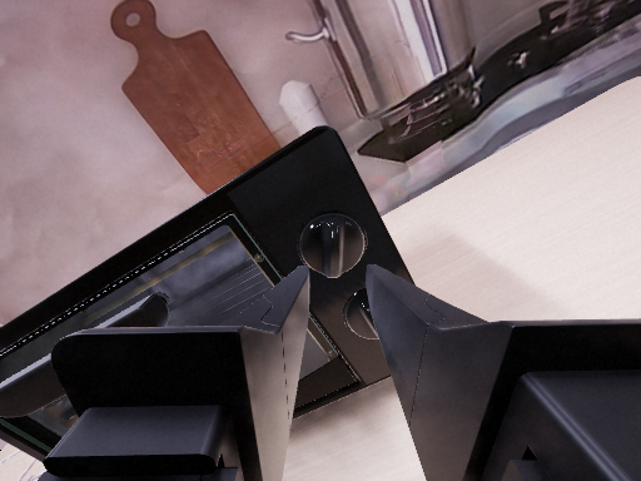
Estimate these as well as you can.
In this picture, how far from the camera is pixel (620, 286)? 7.0 inches or so.
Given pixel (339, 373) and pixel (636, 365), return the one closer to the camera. Pixel (636, 365) is closest.
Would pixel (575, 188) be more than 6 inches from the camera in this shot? yes
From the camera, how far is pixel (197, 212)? The camera is 5.4 inches from pixel (197, 212).
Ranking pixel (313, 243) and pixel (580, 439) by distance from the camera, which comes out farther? It would be pixel (313, 243).
